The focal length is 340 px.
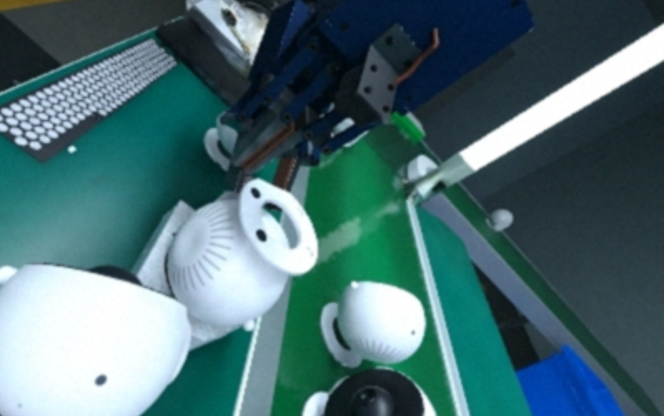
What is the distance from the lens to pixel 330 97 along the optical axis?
0.712 feet

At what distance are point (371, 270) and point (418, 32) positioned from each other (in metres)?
0.558

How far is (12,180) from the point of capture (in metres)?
0.254

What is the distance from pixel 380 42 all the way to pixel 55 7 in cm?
188.6

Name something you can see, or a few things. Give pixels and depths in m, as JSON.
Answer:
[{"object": "black mat", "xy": [227, 74], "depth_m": 0.632}]

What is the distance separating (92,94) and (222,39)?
35.7cm

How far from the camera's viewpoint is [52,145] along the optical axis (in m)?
0.294

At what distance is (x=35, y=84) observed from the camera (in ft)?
1.019

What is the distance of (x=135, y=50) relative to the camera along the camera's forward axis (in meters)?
0.462

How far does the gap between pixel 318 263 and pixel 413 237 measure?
0.498 m

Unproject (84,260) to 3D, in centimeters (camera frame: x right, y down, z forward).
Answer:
(-21.7, 4.5, 27.4)

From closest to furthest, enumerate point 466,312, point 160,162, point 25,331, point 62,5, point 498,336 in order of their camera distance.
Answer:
point 25,331
point 160,162
point 466,312
point 498,336
point 62,5

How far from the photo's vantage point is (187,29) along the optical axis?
600 mm

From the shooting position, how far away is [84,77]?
0.363 m

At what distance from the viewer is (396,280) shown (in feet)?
2.513

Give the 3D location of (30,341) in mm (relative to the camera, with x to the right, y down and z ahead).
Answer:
(-138, 61, 144)

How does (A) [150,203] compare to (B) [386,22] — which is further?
(A) [150,203]

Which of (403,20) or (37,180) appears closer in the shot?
(403,20)
